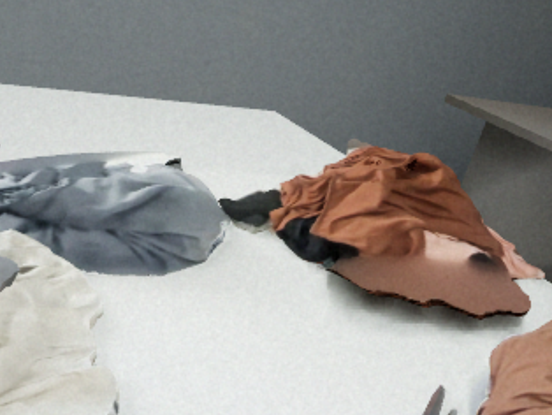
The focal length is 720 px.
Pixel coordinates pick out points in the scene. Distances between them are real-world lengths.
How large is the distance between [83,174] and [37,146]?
271 millimetres

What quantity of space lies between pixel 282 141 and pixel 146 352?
848 millimetres

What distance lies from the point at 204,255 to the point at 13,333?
1.113 ft

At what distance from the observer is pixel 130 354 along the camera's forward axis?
63.7 centimetres

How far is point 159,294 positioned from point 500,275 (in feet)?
1.56

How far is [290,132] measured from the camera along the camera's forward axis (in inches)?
60.03

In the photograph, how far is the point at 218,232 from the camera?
0.89m

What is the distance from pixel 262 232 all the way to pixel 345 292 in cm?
16.3

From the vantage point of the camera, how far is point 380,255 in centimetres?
87.2

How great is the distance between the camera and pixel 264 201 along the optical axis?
1022 mm

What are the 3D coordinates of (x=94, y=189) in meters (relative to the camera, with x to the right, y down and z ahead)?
(-0.199, -0.019, 0.786)

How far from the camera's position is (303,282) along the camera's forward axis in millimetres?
871

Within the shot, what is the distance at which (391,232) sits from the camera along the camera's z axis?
889 mm

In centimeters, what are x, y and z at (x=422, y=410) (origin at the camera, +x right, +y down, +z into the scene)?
(14.0, 19.4, 67.7)

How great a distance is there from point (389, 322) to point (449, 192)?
0.756ft

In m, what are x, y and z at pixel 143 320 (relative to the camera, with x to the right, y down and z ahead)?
(-0.130, 0.111, 0.695)

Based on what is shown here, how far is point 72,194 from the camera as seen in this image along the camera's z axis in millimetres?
755

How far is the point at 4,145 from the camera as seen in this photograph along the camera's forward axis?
1031 mm
